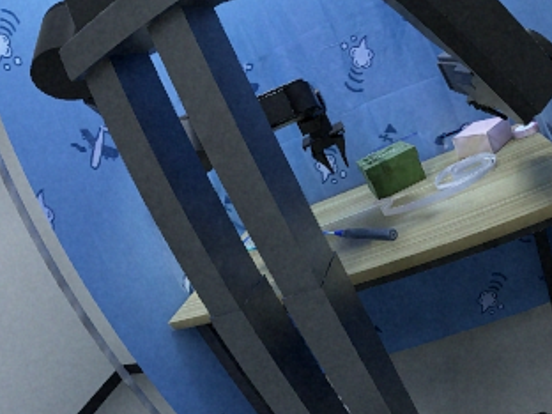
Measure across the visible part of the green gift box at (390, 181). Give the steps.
Real size ≈ 15.7 cm
Edge pixels: (370, 188), (424, 170)
Apparent size = sqrt((424 - 370)^2 + (188 - 170)^2) = 57 px
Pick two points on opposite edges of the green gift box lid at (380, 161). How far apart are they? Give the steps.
Real size ≈ 16.2 cm
Edge pixels: (361, 171), (415, 145)
Apparent size = sqrt((415 - 361)^2 + (171 - 145)^2) = 60 px
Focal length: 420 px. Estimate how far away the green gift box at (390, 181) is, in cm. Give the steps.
Distance from the camera = focal length * real size / apparent size = 420 * 15.7 / 57 = 115.7 cm
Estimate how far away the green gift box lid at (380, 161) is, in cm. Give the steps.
Distance from the camera = focal length * real size / apparent size = 420 * 16.2 / 60 = 113.4 cm
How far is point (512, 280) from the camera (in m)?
1.370
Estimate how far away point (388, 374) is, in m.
0.464
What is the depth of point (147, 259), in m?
0.997
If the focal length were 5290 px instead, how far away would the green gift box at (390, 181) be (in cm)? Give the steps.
Distance from the camera = focal length * real size / apparent size = 5290 * 15.7 / 57 = 1457.1 cm
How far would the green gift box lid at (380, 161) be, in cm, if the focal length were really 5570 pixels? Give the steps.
Distance from the camera = focal length * real size / apparent size = 5570 * 16.2 / 60 = 1503.9 cm
